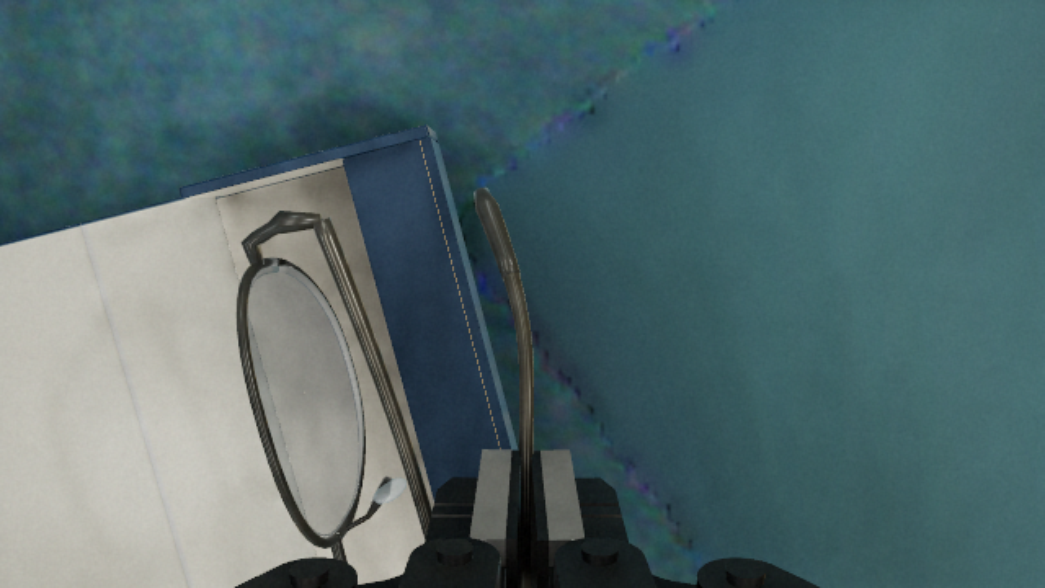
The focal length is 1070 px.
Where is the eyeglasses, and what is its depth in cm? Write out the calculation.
Pixel: (281, 360)
Opposite edges: (251, 409), (385, 364)
Size in pixels = √((385 − 251)² + (409 − 364)²) = 141 px
Physical size ≈ 2.4 cm
Depth = focal length × physical size / size in pixels = 1070 × 2.4 / 141 = 18.2 cm
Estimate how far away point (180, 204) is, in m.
0.231
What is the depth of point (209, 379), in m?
0.235
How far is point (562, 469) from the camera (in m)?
0.172
